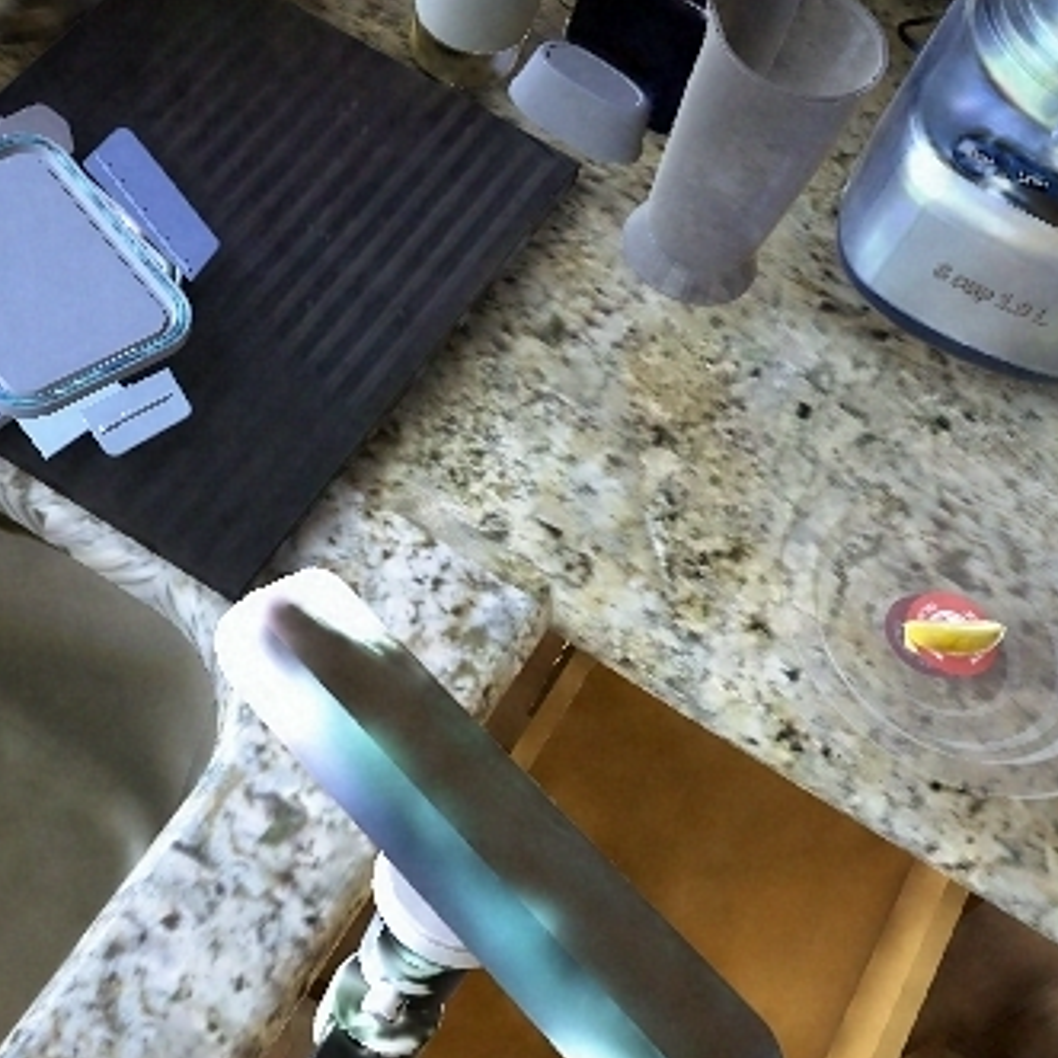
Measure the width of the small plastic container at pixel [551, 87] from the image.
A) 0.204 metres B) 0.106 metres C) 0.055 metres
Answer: C)
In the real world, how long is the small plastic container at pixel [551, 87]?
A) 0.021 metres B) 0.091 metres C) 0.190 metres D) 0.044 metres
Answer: B)
